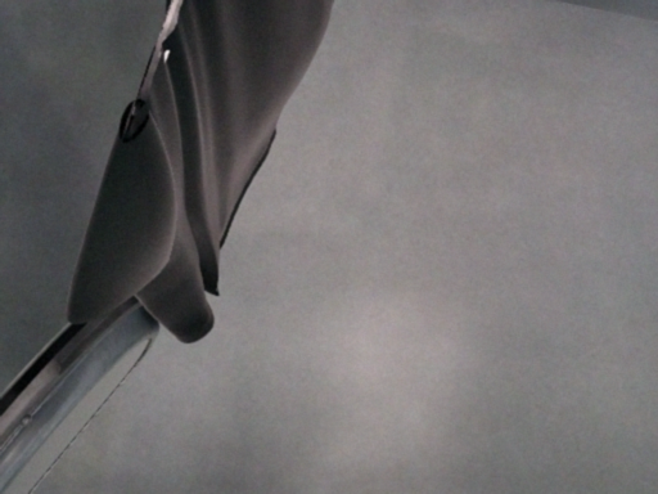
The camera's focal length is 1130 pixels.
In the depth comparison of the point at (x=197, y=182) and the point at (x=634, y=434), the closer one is the point at (x=197, y=182).
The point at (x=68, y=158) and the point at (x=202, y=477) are 59 centimetres apart.
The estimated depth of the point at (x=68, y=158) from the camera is 193 centimetres.
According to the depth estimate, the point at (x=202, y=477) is 184 centimetres from the camera.
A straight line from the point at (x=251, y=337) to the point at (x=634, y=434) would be 68 centimetres long.
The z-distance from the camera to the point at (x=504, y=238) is 199 centimetres.
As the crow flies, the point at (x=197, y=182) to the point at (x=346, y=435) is 96 centimetres.
